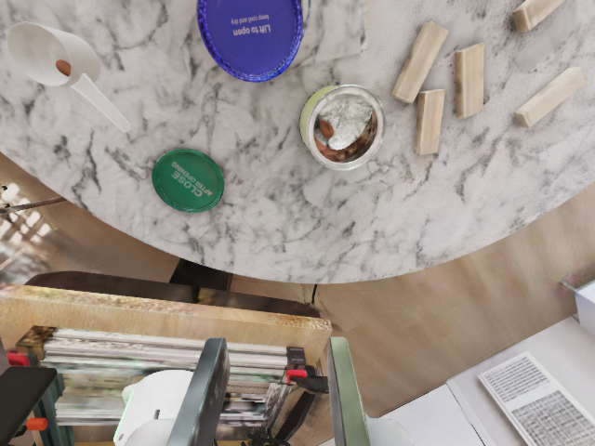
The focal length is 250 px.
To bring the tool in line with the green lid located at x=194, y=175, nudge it left.
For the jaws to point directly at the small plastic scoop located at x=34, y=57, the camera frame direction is up.
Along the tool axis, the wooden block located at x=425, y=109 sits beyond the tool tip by 26.8 cm.
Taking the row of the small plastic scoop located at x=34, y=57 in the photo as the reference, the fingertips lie below it.
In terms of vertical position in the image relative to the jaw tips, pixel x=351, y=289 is further up.
